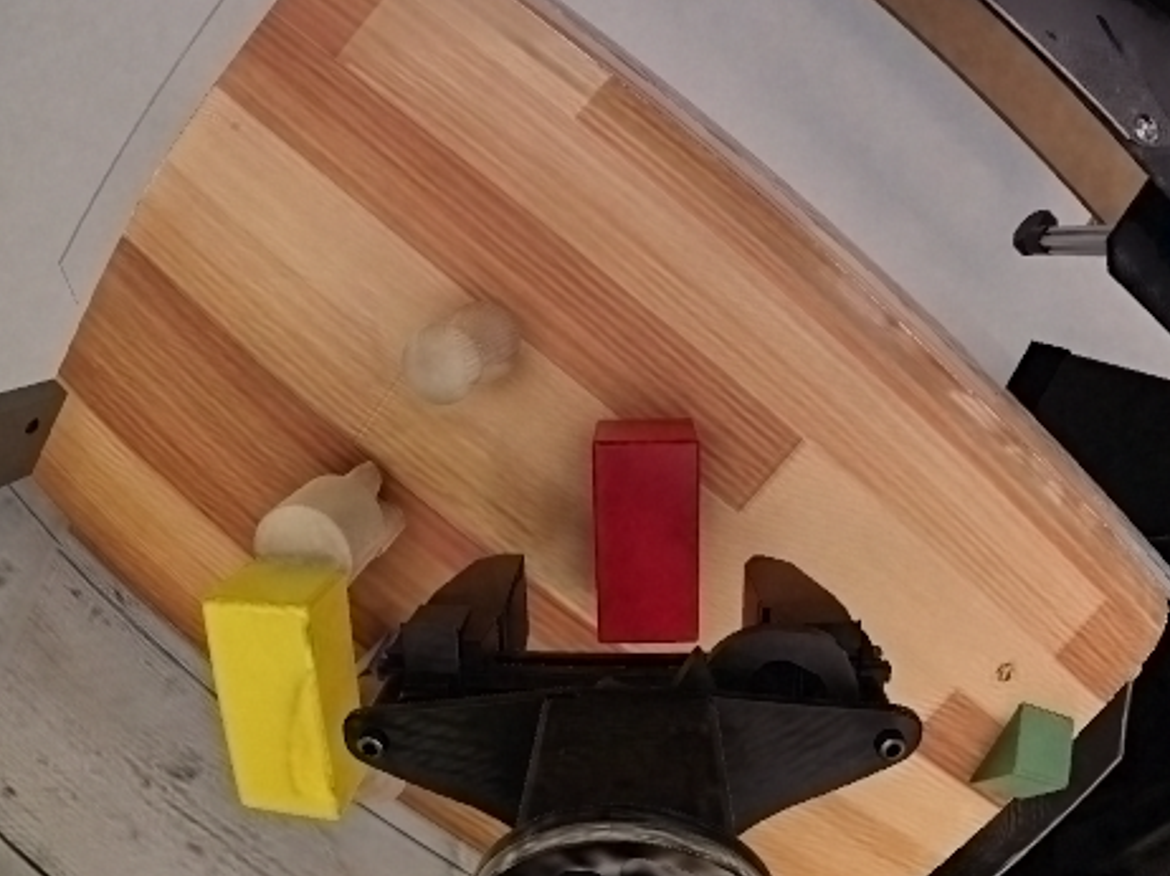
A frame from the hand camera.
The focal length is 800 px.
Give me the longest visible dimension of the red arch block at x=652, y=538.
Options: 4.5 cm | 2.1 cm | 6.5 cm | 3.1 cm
6.5 cm
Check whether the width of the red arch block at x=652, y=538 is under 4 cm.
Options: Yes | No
Yes
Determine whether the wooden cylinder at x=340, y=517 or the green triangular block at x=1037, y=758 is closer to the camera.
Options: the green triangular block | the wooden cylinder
the wooden cylinder
